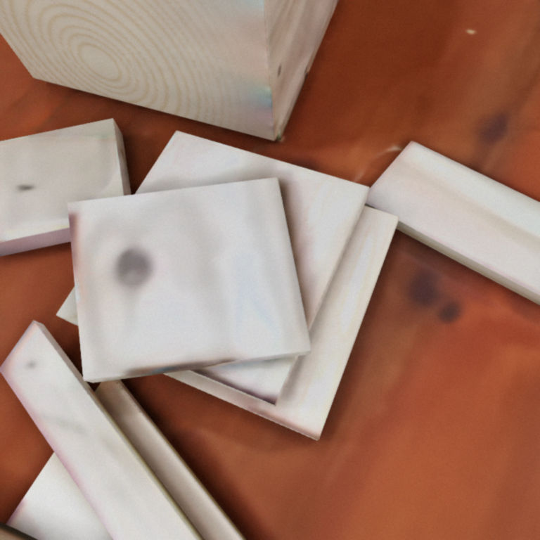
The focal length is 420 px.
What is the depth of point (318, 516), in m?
0.182
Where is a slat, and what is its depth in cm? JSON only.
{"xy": [148, 433], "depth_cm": 19.0}
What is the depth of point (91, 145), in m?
0.244
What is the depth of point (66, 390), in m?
0.190
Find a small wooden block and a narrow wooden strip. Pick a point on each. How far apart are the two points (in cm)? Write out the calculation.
Small wooden block: pixel (188, 272), depth ≈ 18.6 cm
Narrow wooden strip: pixel (74, 418), depth ≈ 18.5 cm
Difference in the image plane ≈ 8.2 cm
Depth difference = 18.6 - 18.5 = 0.1 cm
Straight-line distance = sqrt(difference in the image plane^2 + depth difference^2) = sqrt(8.2^2 + 0.1^2) = 8.2 cm
